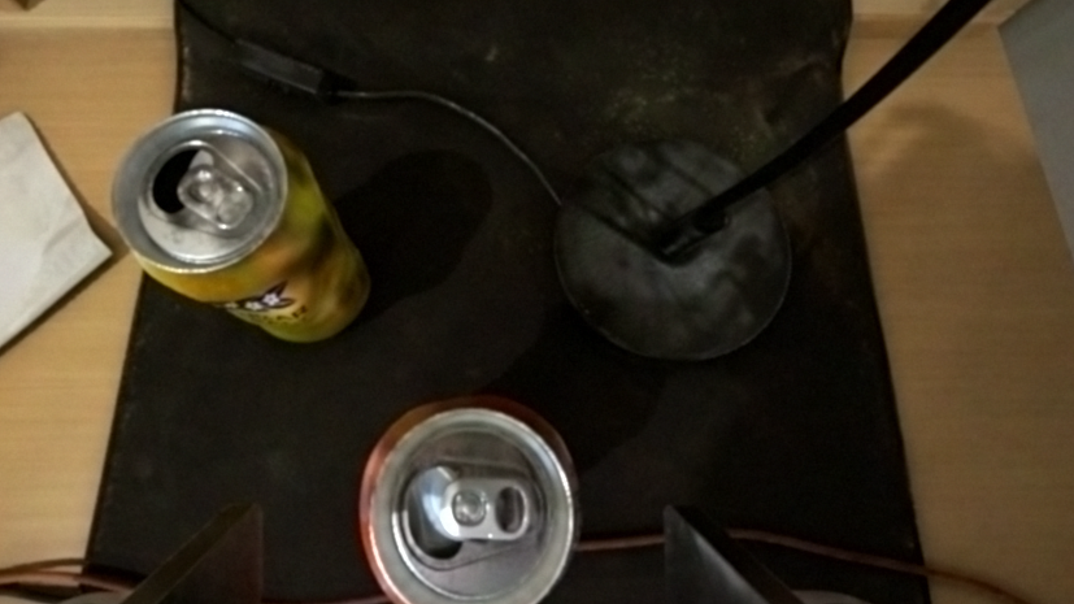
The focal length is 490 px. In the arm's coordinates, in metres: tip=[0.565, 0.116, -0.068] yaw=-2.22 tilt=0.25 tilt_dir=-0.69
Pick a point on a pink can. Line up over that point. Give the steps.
Pink can: pixel (459, 565)
Spot straight below the gripper: (463, 513)
Offset right in the image ≈ 0.000 m
Offset up in the image ≈ -0.013 m
Image right, in the arm's axes = (cos(yaw), sin(yaw)) = (cos(-2.22), sin(-2.22)) = (-0.605, -0.797)
Image up, in the arm's axes = (-sin(yaw), cos(yaw)) = (0.797, -0.605)
Move = offset right × image right + offset up × image up = 0.000 × (-0.605, -0.797) + (-0.013) × (0.797, -0.605) = (-0.010, 0.008) m
New position = tip + move = (0.565, 0.116) + (-0.010, 0.008) = (0.555, 0.124) m
Distance to move = √((-0.010)² + 0.008²) = 0.013 m
Lined up before the move (within 0.02 m)? 0.013 < 0.02, so yes
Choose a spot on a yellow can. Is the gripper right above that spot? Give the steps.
Yellow can: pixel (227, 221)
Spot straight below the gripper: (463, 513)
Offset right in the image ≈ -0.073 m
Offset up in the image ≈ 0.085 m
Image right, in the arm's axes = (cos(yaw), sin(yaw)) = (cos(-2.22), sin(-2.22)) = (-0.605, -0.797)
Image up, in the arm's axes = (-sin(yaw), cos(yaw)) = (0.797, -0.605)
Move = offset right × image right + offset up × image up = -0.073 × (-0.605, -0.797) + 0.085 × (0.797, -0.605) = (0.112, 0.007) m
New position = tip + move = (0.565, 0.116) + (0.112, 0.007) = (0.677, 0.123) m
Distance to move = √(0.112² + 0.007²) = 0.112 m
Lined up (within 0.02 m)? 0.112 ≥ 0.02, so no
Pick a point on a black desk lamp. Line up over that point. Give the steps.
Black desk lamp: pixel (651, 289)
Spot straight below the gripper: (463, 513)
Offset right in the image ≈ 0.096 m
Offset up in the image ≈ 0.089 m
Image right, in the arm's axes = (cos(yaw), sin(yaw)) = (cos(-2.22), sin(-2.22)) = (-0.605, -0.797)
Image up, in the arm's axes = (-sin(yaw), cos(yaw)) = (0.797, -0.605)
Move = offset right × image right + offset up × image up = 0.096 × (-0.605, -0.797) + 0.089 × (0.797, -0.605) = (0.013, -0.130) m
New position = tip + move = (0.565, 0.116) + (0.013, -0.130) = (0.578, -0.014) m
Distance to move = √(0.013² + (-0.130)²) = 0.131 m
Lined up before the move (within 0.02 m)? 0.131 ≥ 0.02, so no
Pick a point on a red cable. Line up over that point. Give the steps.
Red cable: pixel (920, 569)
Spot straight below the gripper: (463, 513)
Offset right in the image ≈ 0.217 m
Offset up in the image ≈ -0.043 m
Image right, in the arm's axes = (cos(yaw), sin(yaw)) = (cos(-2.22), sin(-2.22)) = (-0.605, -0.797)
Image up, in the arm's axes = (-sin(yaw), cos(yaw)) = (0.797, -0.605)
Move = offset right × image right + offset up × image up = 0.217 × (-0.605, -0.797) + (-0.043) × (0.797, -0.605) = (-0.166, -0.147) m
New position = tip + move = (0.565, 0.116) + (-0.166, -0.147) = (0.399, -0.031) m
Distance to move = √((-0.166)² + (-0.147)²) = 0.222 m
Lined up before the move (within 0.02 m)? 0.222 ≥ 0.02, so no
